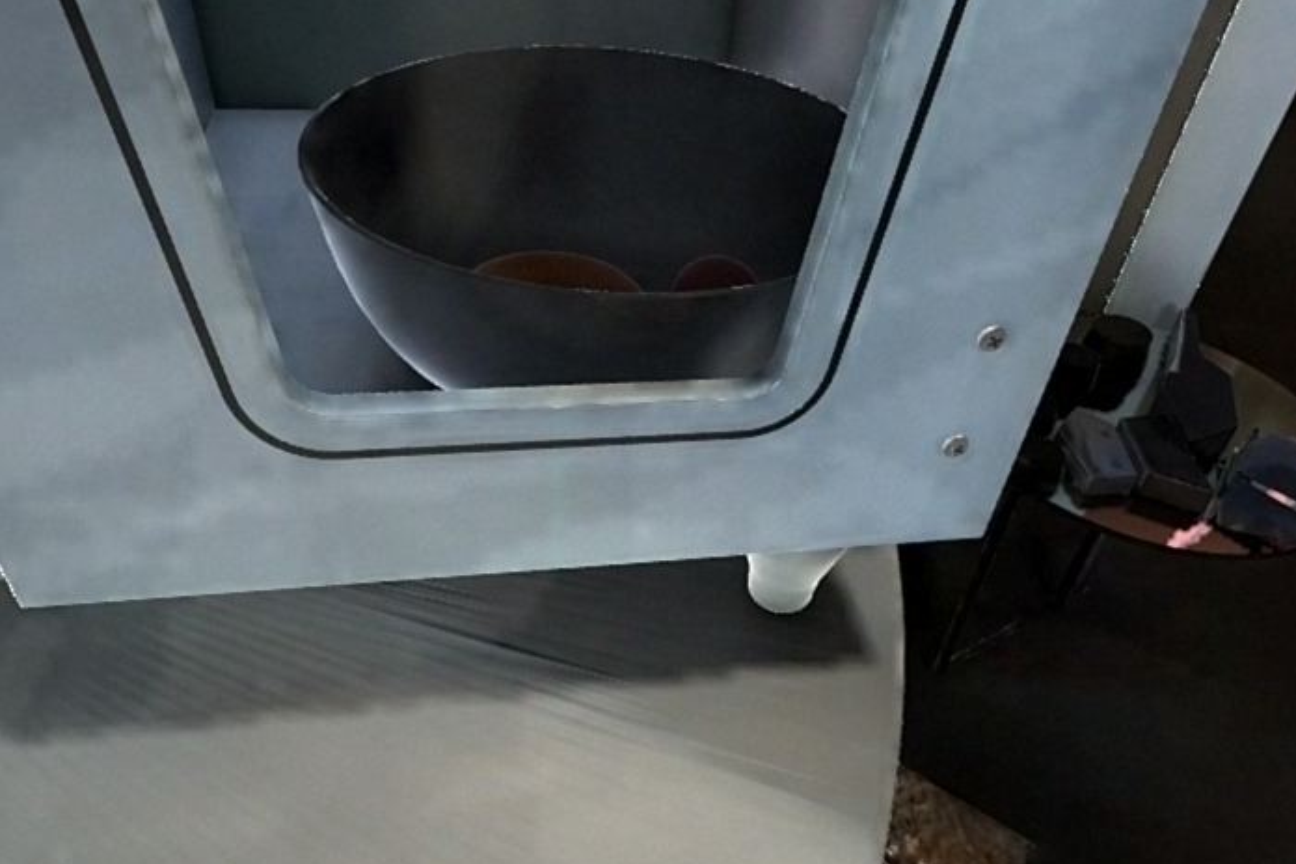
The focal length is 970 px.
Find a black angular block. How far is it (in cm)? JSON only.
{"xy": [1187, 481], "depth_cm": 99.3}
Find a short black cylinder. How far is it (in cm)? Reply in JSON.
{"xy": [1112, 339], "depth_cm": 115.3}
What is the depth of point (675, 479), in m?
0.241
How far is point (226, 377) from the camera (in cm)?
20.0
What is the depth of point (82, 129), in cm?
16.4
